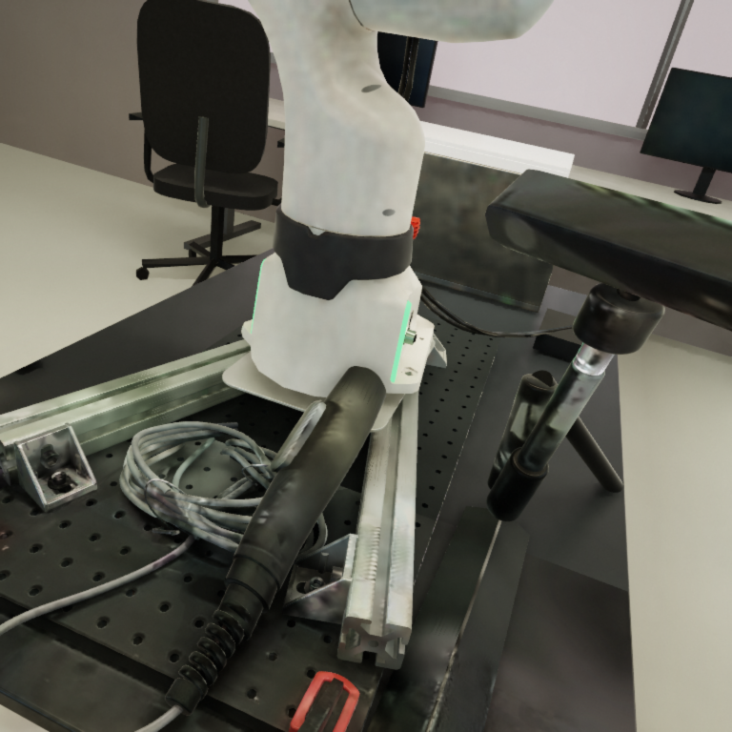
3D distance between the thick black cylinder at pixel (x=328, y=424) and the grey cable at pixel (x=132, y=472) (mm): 144
dist pixel (x=17, y=553) to pixel (x=520, y=20) (mm): 474
the grey cable at pixel (x=132, y=472) depth (mm): 417
line length pixel (x=499, y=433) to pixel (x=234, y=523) (mm): 326
est. distance pixel (x=559, y=351) to pixel (x=410, y=230) (mm): 416
